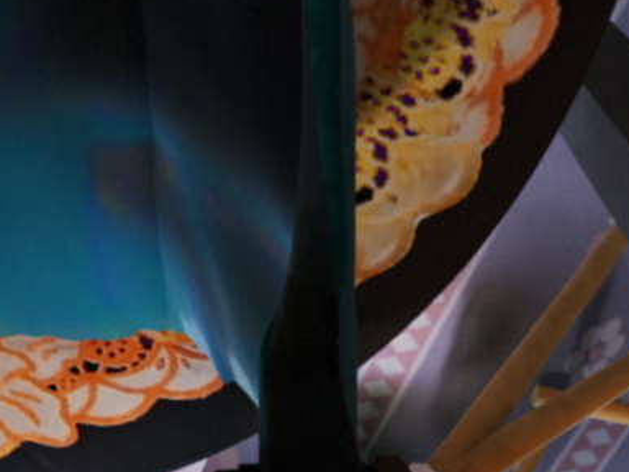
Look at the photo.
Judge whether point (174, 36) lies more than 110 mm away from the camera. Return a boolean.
True
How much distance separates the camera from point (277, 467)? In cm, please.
8.6 cm.
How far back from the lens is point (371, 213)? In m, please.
0.244 m.
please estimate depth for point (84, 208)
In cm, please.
23.5 cm.
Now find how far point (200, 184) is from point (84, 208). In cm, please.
4.1 cm.
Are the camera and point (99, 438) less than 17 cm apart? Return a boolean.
False
